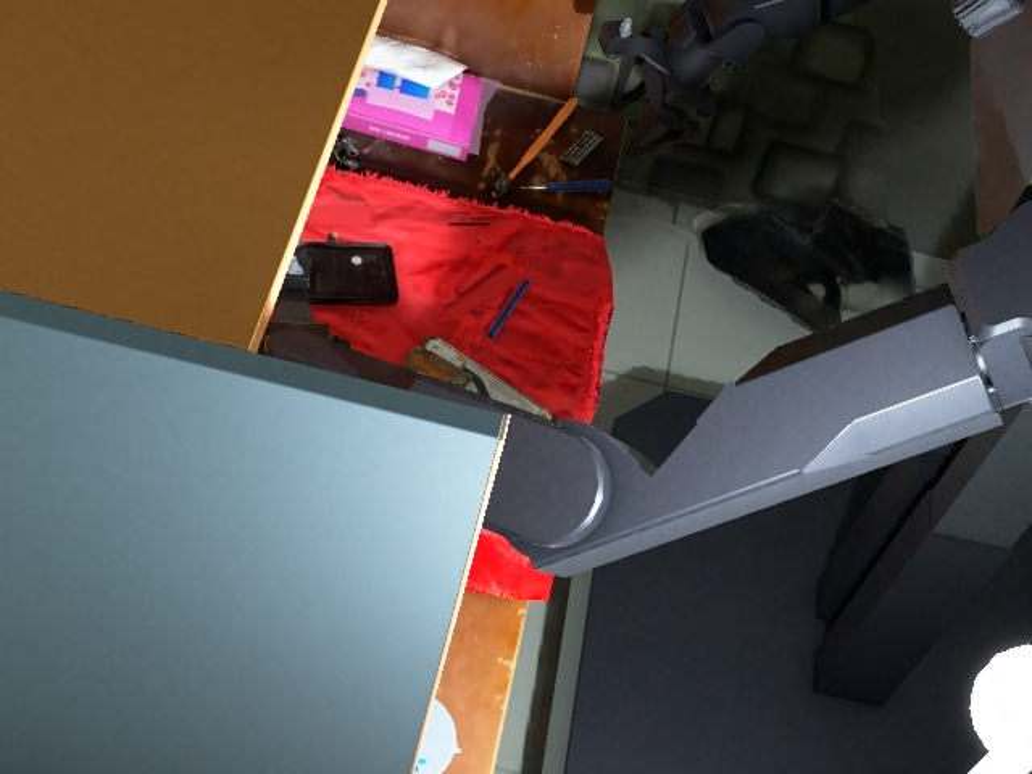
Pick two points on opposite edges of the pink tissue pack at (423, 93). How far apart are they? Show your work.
Physical span ≈ 11.0 cm
Endpoints: (408, 144), (437, 53)
Span in pixels = √((437 − 408)² + (144 − 53)²) = 96 px
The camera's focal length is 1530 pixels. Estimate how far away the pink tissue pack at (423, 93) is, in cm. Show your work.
Distance from the camera = focal length × physical span ÷ span in pixels = 1530 × 11.0 ÷ 96 = 175.3 cm
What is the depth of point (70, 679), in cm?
99.3
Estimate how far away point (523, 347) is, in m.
1.526
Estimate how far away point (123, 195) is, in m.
0.742
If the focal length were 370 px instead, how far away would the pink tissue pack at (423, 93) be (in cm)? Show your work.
Distance from the camera = focal length × physical span ÷ span in pixels = 370 × 11.0 ÷ 96 = 42.4 cm
